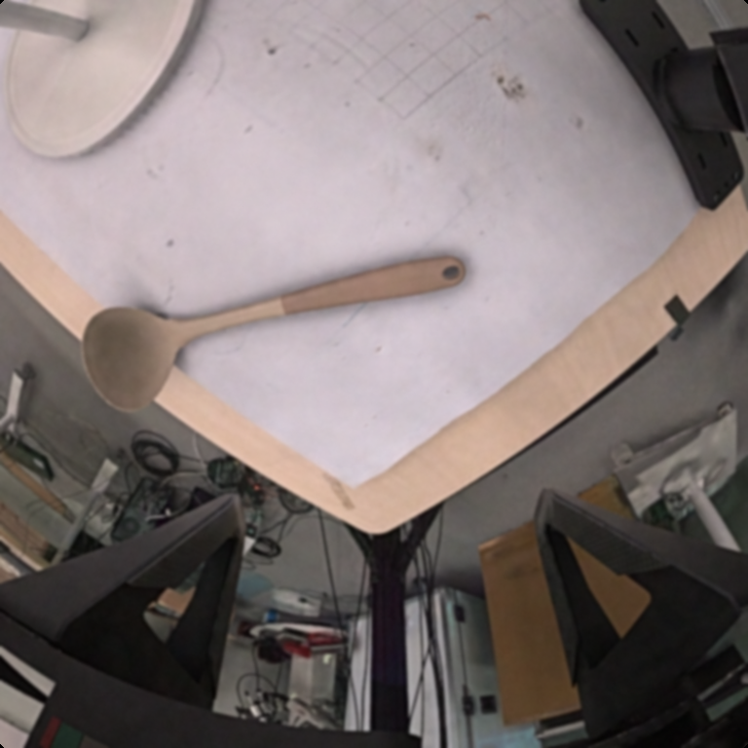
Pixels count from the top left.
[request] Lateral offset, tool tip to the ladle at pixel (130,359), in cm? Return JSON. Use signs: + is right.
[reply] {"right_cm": -22}
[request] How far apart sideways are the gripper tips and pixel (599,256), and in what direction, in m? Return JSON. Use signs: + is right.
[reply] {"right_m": 0.17}
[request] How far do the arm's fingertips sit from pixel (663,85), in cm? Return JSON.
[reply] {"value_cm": 31}
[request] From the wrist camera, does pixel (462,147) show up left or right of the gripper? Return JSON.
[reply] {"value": "right"}
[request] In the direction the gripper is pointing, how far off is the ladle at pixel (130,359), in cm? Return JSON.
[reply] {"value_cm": 17}
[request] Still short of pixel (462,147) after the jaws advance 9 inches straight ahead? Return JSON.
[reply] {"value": false}
